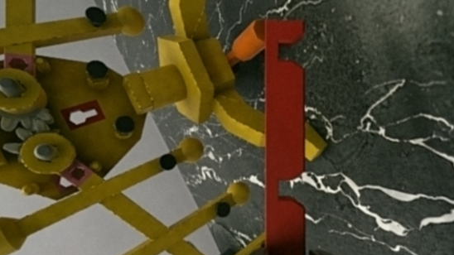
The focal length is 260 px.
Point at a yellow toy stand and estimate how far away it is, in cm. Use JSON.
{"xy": [181, 72], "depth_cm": 18.2}
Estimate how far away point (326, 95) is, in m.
0.172
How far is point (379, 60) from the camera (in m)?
0.134
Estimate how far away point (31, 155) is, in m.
0.137
